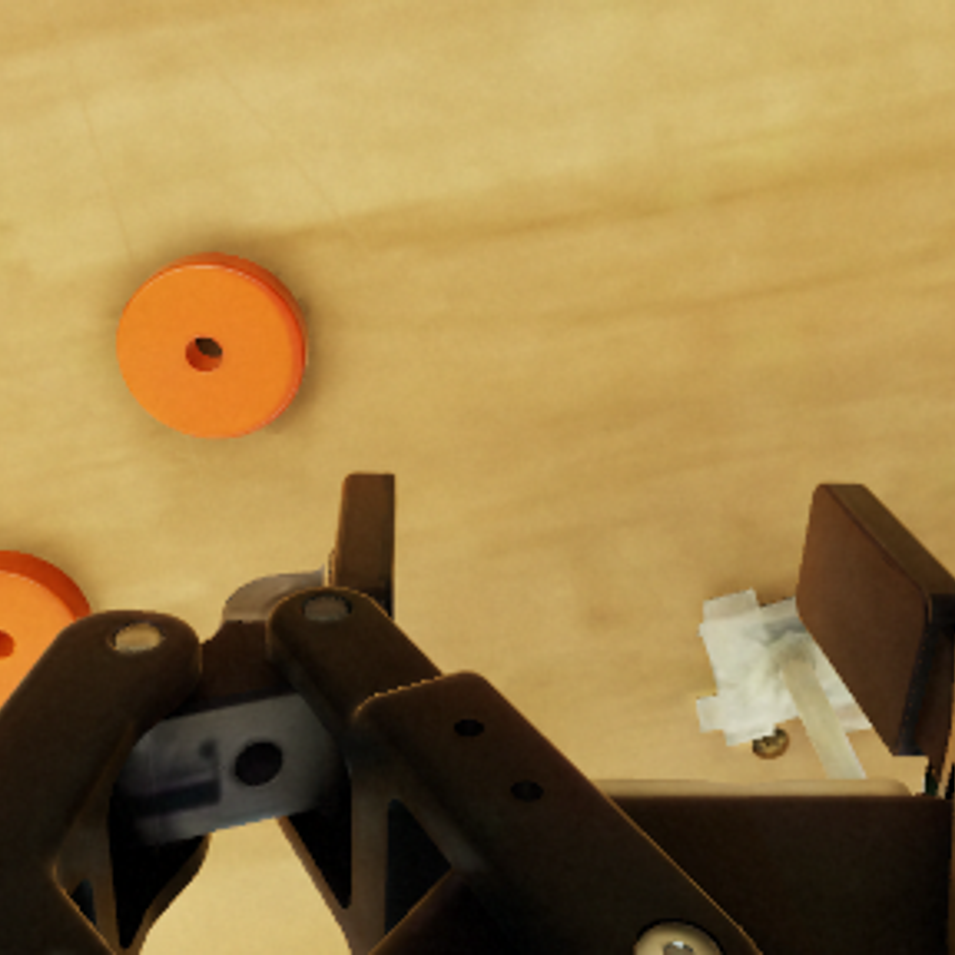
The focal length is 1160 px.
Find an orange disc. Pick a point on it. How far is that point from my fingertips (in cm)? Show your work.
Where the fingertips would meet: at (597, 522), depth ~ 17.4 cm
Orange disc: at (177, 290), depth ~ 22.5 cm
Ahead = object depth - fingertip depth = 22.5 - 17.4 = 5.1 cm
Right of the fingertips ~ -7.6 cm
Down from the fingertips ~ -4.3 cm
Straight-line distance = sqrt(ahead**2 + right**2 + down**2) = sqrt(5.1**2 + (-7.6)**2 + (-4.3)**2) = 10.1 cm
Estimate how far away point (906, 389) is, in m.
0.25
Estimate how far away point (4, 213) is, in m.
0.23
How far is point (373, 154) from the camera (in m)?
0.23
